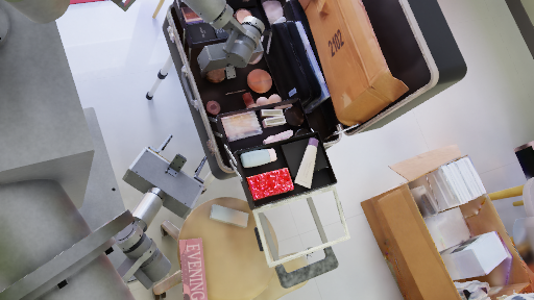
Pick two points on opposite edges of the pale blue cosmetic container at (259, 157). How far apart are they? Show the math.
Real size ≈ 8.3 cm
Edge pixels: (240, 161), (270, 155)
Size in pixels = sqrt((270 - 240)^2 + (161 - 155)^2) = 31 px
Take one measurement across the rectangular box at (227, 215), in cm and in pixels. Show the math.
Real size ≈ 11.6 cm
Edge pixels: (210, 211), (247, 220)
Size in pixels = sqrt((247 - 210)^2 + (220 - 211)^2) = 38 px
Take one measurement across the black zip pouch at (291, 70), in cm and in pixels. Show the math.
Real size ≈ 27.5 cm
Edge pixels: (273, 23), (306, 108)
Size in pixels = sqrt((306 - 273)^2 + (108 - 23)^2) = 91 px
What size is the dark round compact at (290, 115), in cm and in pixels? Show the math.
Real size ≈ 5.9 cm
Edge pixels: (285, 110), (300, 124)
Size in pixels = sqrt((300 - 285)^2 + (124 - 110)^2) = 21 px
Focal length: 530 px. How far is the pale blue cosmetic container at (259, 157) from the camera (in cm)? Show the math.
Distance from the camera = focal length * real size / size in pixels = 530 * 8.3 / 31 = 141.9 cm
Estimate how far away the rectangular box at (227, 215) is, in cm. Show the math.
Distance from the camera = focal length * real size / size in pixels = 530 * 11.6 / 38 = 161.8 cm
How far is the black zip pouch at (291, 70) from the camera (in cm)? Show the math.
Distance from the camera = focal length * real size / size in pixels = 530 * 27.5 / 91 = 160.2 cm
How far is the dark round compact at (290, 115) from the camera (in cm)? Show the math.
Distance from the camera = focal length * real size / size in pixels = 530 * 5.9 / 21 = 148.9 cm
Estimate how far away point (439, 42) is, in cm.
131.1
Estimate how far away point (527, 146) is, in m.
2.633
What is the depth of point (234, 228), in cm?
161.8
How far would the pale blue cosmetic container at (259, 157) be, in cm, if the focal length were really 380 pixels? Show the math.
Distance from the camera = focal length * real size / size in pixels = 380 * 8.3 / 31 = 101.7 cm
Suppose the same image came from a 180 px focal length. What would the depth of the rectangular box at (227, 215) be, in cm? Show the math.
Distance from the camera = focal length * real size / size in pixels = 180 * 11.6 / 38 = 54.9 cm
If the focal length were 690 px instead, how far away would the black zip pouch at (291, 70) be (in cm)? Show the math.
Distance from the camera = focal length * real size / size in pixels = 690 * 27.5 / 91 = 208.5 cm
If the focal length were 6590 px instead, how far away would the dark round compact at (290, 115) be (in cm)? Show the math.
Distance from the camera = focal length * real size / size in pixels = 6590 * 5.9 / 21 = 1851.5 cm
